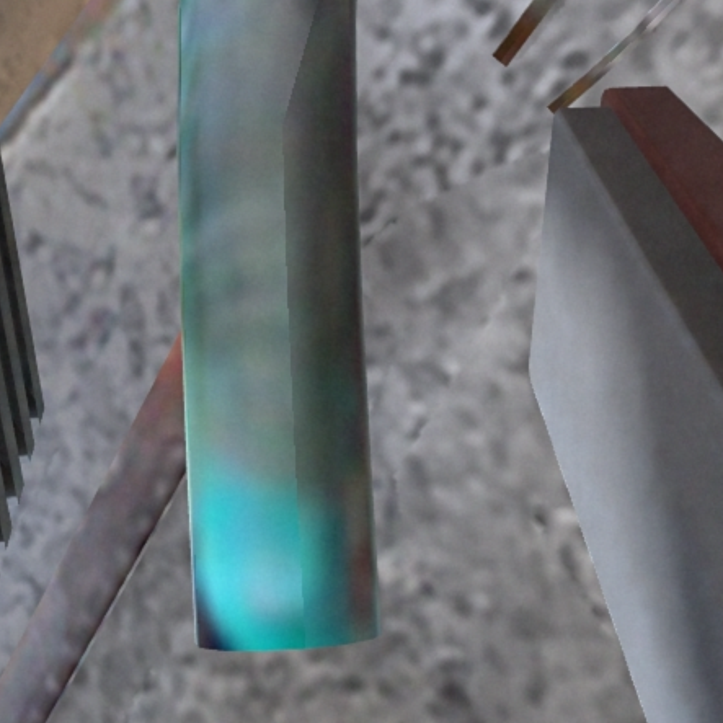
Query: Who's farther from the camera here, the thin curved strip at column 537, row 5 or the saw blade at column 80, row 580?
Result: Between the thin curved strip at column 537, row 5 and the saw blade at column 80, row 580, the greater distance from the camera belongs to the saw blade.
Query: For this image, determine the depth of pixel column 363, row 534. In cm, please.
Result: Relative to the camera, pixel column 363, row 534 sits at a depth of 7 centimetres.
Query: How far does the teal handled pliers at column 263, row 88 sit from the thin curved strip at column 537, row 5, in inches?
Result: Between the thin curved strip at column 537, row 5 and the teal handled pliers at column 263, row 88, the distance is 4 inches.
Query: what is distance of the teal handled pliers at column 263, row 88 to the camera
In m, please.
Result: Along the camera's viewing axis, the teal handled pliers at column 263, row 88 is 0.07 metres out.
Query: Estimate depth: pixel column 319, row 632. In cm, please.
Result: The range from the camera to pixel column 319, row 632 is 7 centimetres.
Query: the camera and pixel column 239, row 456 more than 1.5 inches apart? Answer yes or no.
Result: yes
